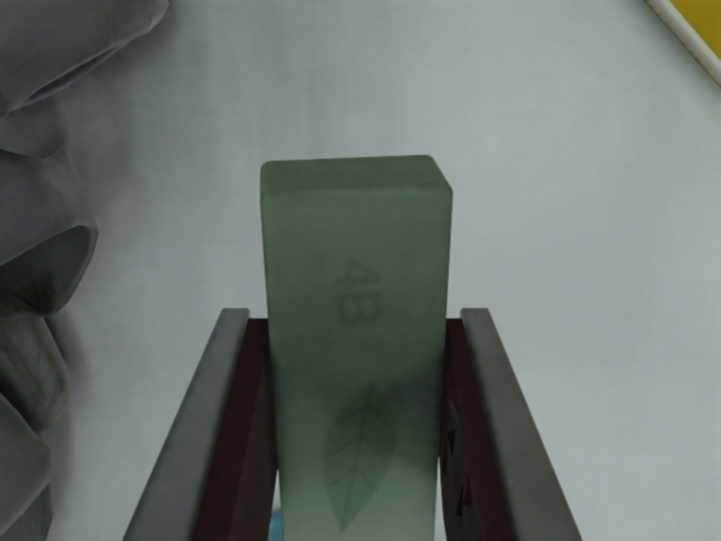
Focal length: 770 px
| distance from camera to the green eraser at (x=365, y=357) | 9.0 cm |
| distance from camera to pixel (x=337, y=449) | 9.5 cm |
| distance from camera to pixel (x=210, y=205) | 20.3 cm |
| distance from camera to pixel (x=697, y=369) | 24.9 cm |
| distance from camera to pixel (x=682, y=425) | 25.9 cm |
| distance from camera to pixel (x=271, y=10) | 18.4 cm |
